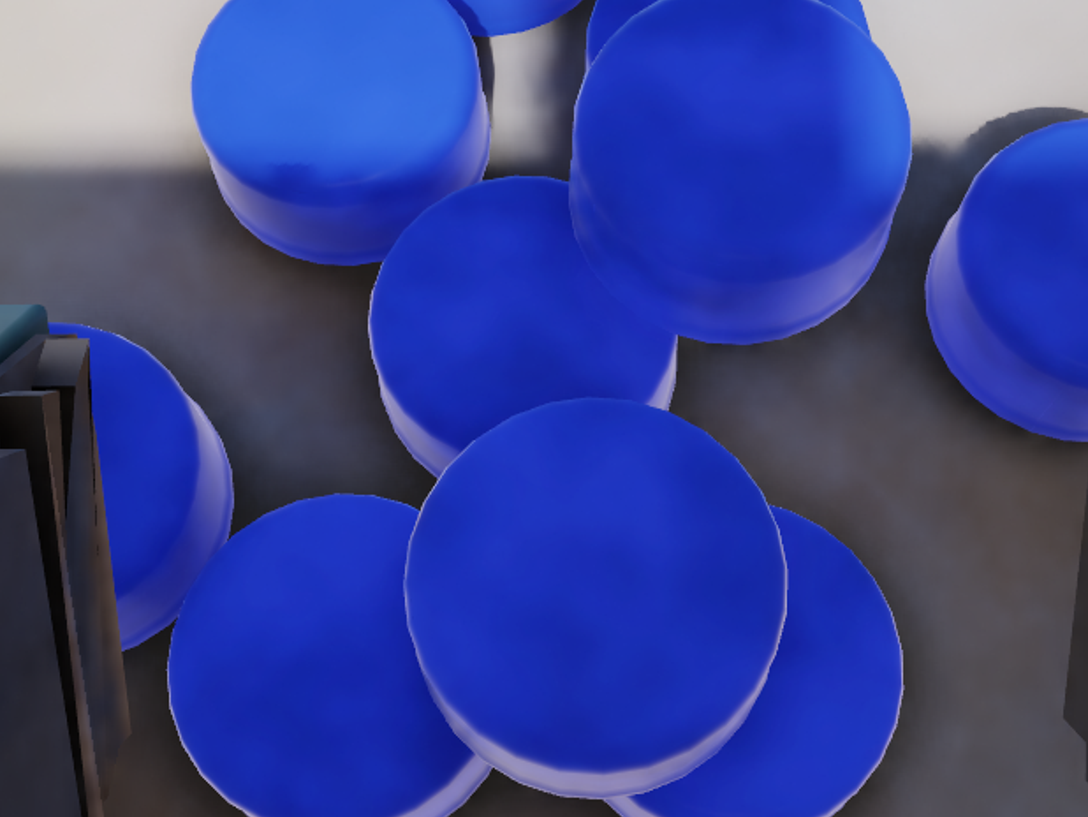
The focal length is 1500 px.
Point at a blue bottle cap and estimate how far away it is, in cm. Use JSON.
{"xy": [631, 608], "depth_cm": 10.7}
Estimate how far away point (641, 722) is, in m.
0.104
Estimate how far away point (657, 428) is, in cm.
11.2
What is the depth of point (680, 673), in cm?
10.5
